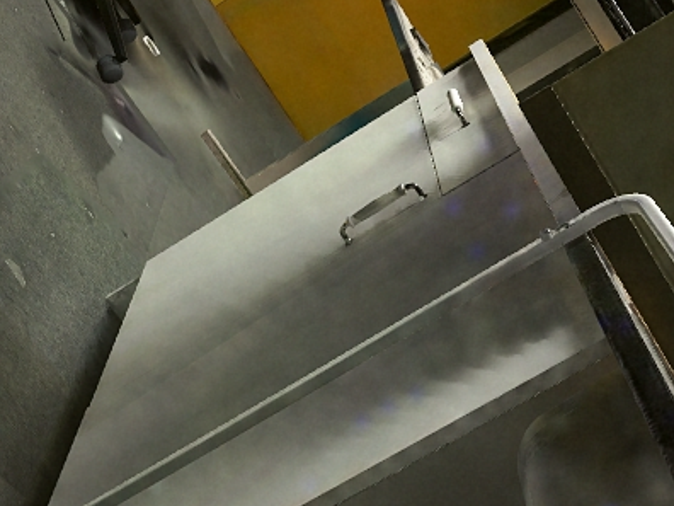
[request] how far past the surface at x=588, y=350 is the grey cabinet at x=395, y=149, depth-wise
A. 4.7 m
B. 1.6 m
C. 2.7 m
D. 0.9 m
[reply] D
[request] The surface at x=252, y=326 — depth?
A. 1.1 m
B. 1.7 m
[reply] B
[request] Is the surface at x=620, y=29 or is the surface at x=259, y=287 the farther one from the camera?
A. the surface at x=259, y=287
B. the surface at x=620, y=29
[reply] A
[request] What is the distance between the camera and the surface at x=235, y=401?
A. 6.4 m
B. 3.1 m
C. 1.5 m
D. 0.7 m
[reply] C
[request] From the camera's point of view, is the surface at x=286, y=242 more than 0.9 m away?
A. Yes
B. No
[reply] A
